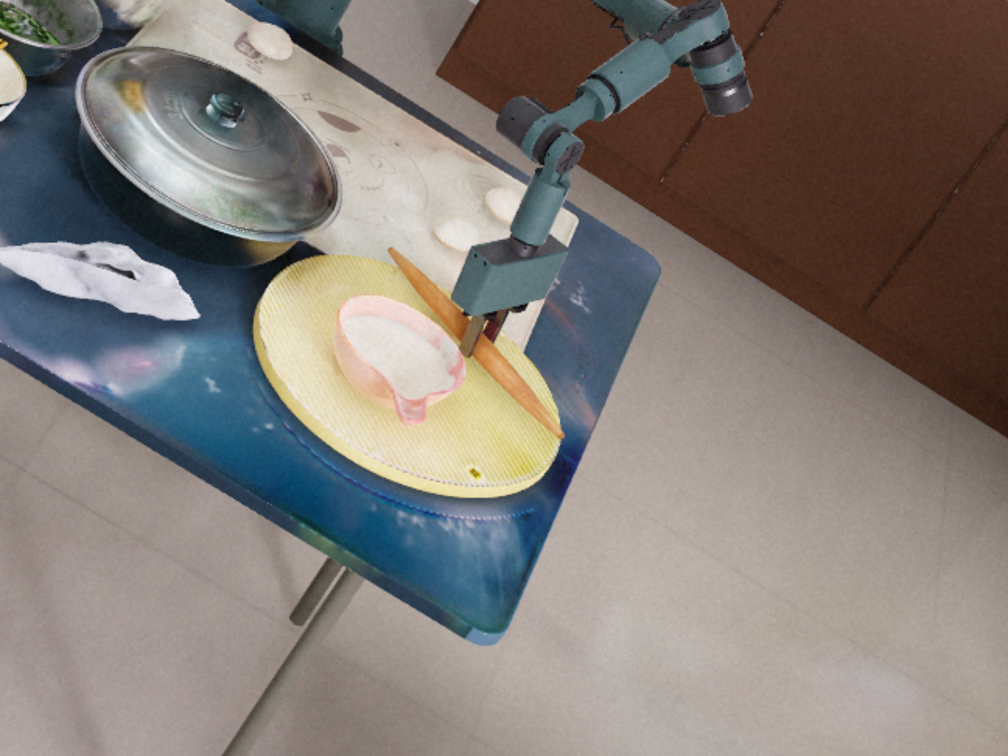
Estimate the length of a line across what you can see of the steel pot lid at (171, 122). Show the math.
Actual span ~ 33.5 cm
Edges: (82, 78), (335, 204)
Apparent span = sqrt((335 - 82)**2 + (204 - 78)**2) = 283 px
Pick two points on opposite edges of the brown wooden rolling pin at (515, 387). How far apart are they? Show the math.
Actual span ~ 16.1 cm
Edges: (477, 344), (562, 438)
Apparent span = sqrt((562 - 477)**2 + (438 - 344)**2) = 127 px
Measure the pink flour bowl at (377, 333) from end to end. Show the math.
Actual span ~ 16.8 cm
Edges: (343, 303), (440, 400)
Apparent span = sqrt((440 - 343)**2 + (400 - 303)**2) = 137 px
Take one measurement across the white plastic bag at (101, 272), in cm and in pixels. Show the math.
Actual span ~ 20.6 cm
Edges: (9, 247), (189, 296)
Apparent span = sqrt((189 - 9)**2 + (296 - 247)**2) = 187 px
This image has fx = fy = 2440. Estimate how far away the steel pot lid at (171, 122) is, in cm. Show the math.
Depth = focal length * actual span / apparent span = 2440 * 33.5 / 283 = 288.8 cm
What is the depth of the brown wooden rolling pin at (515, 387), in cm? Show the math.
Depth = focal length * actual span / apparent span = 2440 * 16.1 / 127 = 309.3 cm
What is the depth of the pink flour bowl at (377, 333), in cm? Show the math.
Depth = focal length * actual span / apparent span = 2440 * 16.8 / 137 = 299.2 cm
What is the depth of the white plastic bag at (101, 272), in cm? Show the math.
Depth = focal length * actual span / apparent span = 2440 * 20.6 / 187 = 268.8 cm
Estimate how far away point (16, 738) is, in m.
3.296
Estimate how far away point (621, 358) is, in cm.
326.7
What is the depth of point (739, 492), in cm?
470.3
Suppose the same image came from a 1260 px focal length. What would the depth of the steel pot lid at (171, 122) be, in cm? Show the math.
Depth = focal length * actual span / apparent span = 1260 * 33.5 / 283 = 149.2 cm
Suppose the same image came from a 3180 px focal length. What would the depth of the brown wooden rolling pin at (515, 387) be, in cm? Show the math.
Depth = focal length * actual span / apparent span = 3180 * 16.1 / 127 = 403.1 cm
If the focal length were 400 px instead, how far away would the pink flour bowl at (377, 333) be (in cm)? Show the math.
Depth = focal length * actual span / apparent span = 400 * 16.8 / 137 = 49.1 cm
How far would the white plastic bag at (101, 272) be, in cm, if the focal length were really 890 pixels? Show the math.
Depth = focal length * actual span / apparent span = 890 * 20.6 / 187 = 98.0 cm
